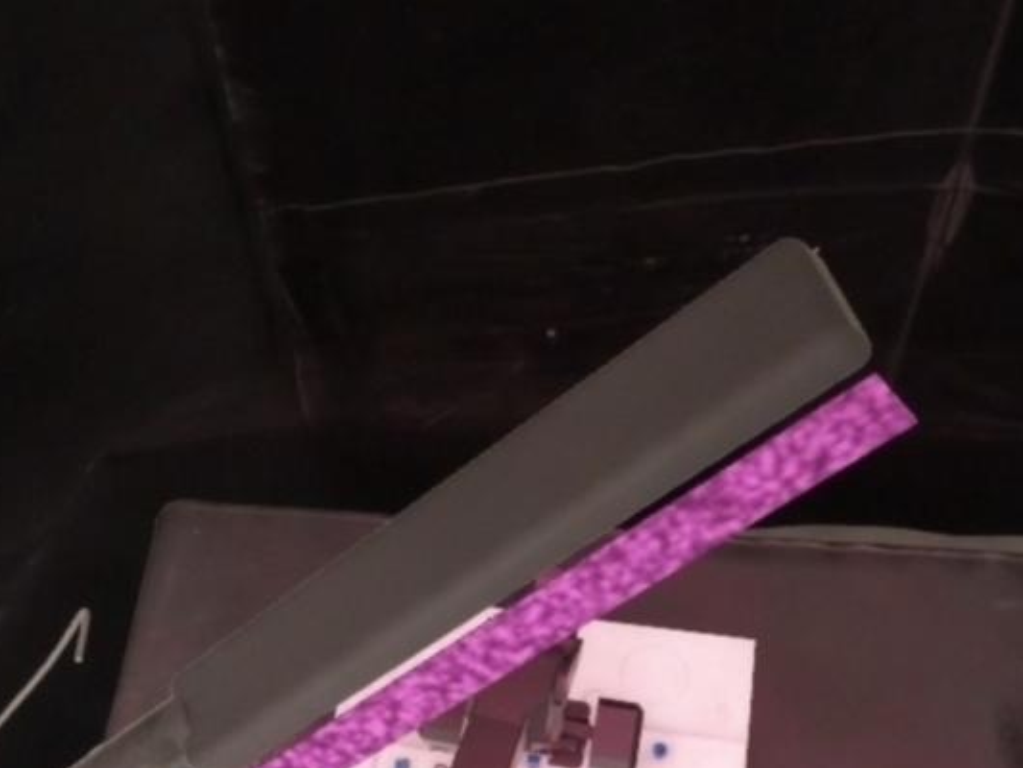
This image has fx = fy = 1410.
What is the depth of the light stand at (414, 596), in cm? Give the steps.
Real span ≈ 5.6 cm
Edge pixels: (372, 533), (442, 637)
Span in the image = √((442 − 372)² + (637 − 533)²) = 125 px
Depth = focal length × real span / span in the image = 1410 × 5.6 / 125 = 63.2 cm
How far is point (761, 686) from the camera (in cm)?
132.8
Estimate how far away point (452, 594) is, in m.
0.602
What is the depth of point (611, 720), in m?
1.180
